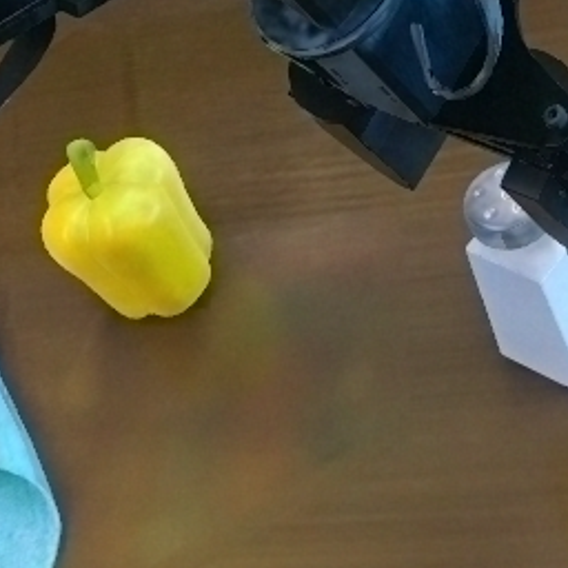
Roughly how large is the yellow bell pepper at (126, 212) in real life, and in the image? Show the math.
Real size ≈ 6.1 cm
Edge pixels: (126, 139), (126, 315)
Apparent size = 315 - 139 = 176 px
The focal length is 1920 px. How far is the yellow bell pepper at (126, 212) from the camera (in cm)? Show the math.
Distance from the camera = focal length × real size / apparent size = 1920 × 6.1 / 176 = 66.5 cm
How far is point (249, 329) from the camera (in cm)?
63.9
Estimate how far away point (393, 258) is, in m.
0.63
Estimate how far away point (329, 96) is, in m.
0.49
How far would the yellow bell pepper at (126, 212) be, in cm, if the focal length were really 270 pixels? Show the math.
Distance from the camera = focal length × real size / apparent size = 270 × 6.1 / 176 = 9.4 cm
